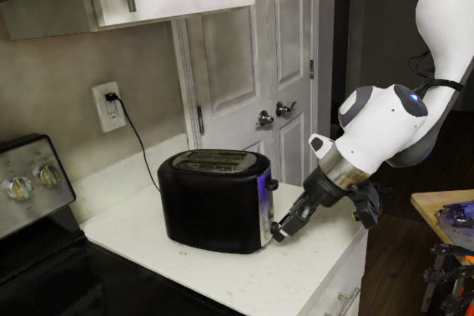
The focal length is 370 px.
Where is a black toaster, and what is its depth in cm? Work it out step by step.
Pixel: (209, 205)
Edges: (161, 201), (273, 201)
Size in the image = 273 - 161 = 112 px
Actual size ≈ 24.1 cm
Distance from the camera = focal length × actual size / size in the image = 370 × 24.1 / 112 = 79.6 cm
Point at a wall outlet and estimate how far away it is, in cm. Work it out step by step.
Pixel: (111, 117)
Edges: (104, 83), (115, 128)
Size in the image = √((115 - 104)² + (128 - 83)²) = 46 px
Actual size ≈ 12.4 cm
Distance from the camera = focal length × actual size / size in the image = 370 × 12.4 / 46 = 99.7 cm
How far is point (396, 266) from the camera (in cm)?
204.5
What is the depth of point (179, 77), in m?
1.200
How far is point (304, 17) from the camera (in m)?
1.754
